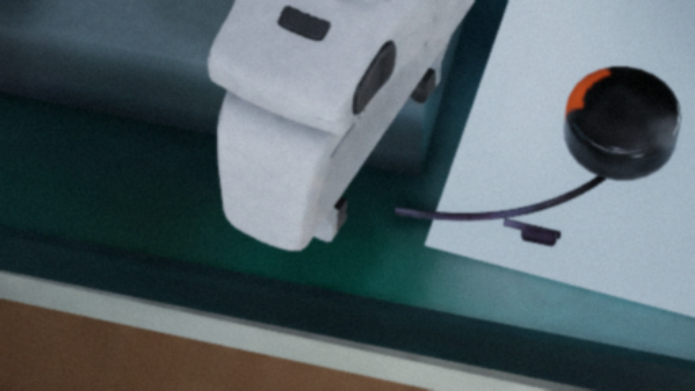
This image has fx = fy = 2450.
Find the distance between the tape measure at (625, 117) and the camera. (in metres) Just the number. 1.30
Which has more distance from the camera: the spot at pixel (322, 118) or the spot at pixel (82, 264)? spot at pixel (82, 264)
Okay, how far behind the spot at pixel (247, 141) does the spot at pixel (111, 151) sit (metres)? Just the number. 0.31
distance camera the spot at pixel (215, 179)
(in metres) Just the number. 1.31
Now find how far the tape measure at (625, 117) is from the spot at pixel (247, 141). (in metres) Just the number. 0.35
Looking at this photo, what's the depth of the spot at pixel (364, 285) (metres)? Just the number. 1.28
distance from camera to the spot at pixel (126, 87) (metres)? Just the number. 1.31
